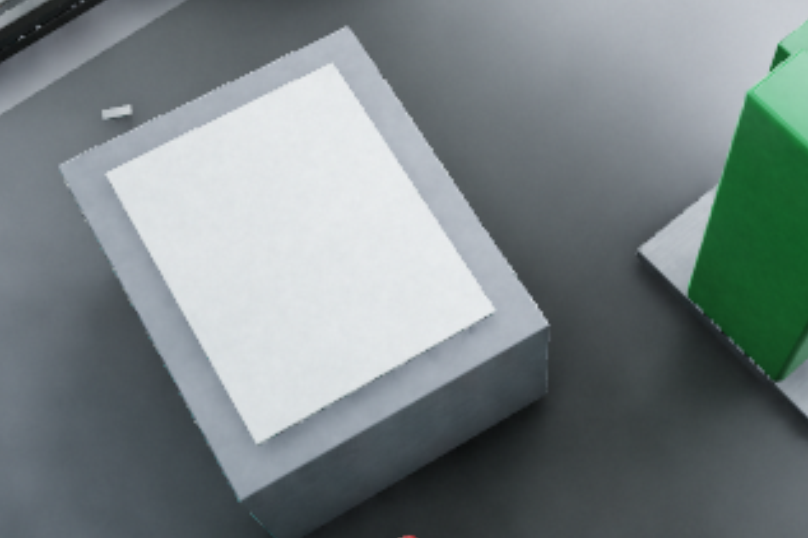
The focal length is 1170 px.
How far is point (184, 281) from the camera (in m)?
0.443
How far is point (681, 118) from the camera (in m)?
0.574
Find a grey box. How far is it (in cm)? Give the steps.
Location: (401, 424)
Edge pixels: (217, 89), (422, 466)
Apparent span = √((422 − 217)² + (466 − 89)²) = 429 px
Real span ≈ 17.4 cm
Depth = focal length × real span ÷ apparent span = 1170 × 17.4 ÷ 429 = 47.5 cm
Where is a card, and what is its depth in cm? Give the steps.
Location: (251, 256)
Edge pixels: (181, 310), (409, 182)
Apparent span = √((409 − 181)² + (310 − 182)²) = 261 px
Real span ≈ 10.0 cm
Depth = focal length × real span ÷ apparent span = 1170 × 10.0 ÷ 261 = 44.8 cm
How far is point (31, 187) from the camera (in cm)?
54.7
